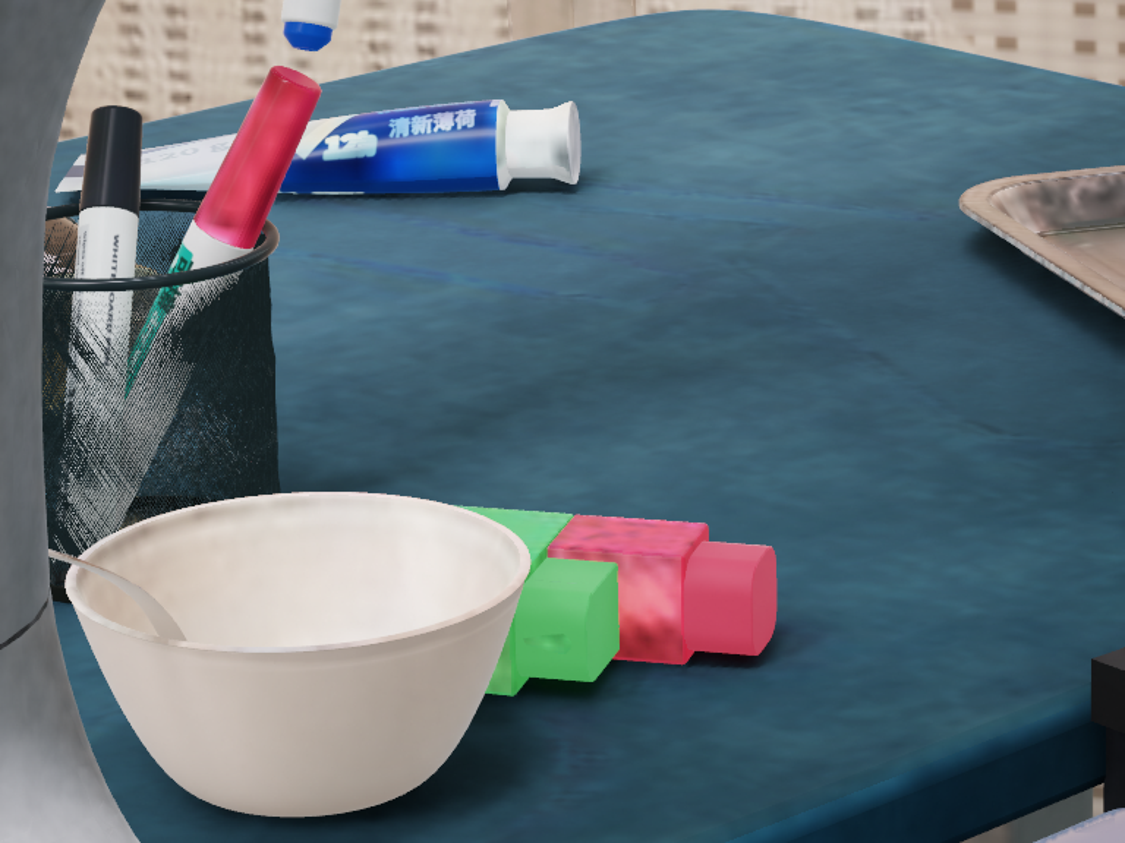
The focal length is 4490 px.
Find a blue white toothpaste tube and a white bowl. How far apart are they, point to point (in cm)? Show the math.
Blue white toothpaste tube: pixel (343, 151), depth ≈ 168.4 cm
White bowl: pixel (365, 703), depth ≈ 108.6 cm
Difference in the image plane ≈ 17.3 cm
Depth difference = 168.4 - 108.6 = 59.8 cm
Total distance = sqrt(difference in the image plane^2 + depth difference^2) = sqrt(17.3^2 + 59.8^2) = 62.3 cm
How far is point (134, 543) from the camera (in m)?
1.16
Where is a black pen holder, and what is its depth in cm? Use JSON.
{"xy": [233, 362], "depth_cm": 126.3}
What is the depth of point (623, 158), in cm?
174.2
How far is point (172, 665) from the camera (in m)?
1.08
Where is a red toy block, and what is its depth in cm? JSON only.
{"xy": [711, 584], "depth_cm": 120.2}
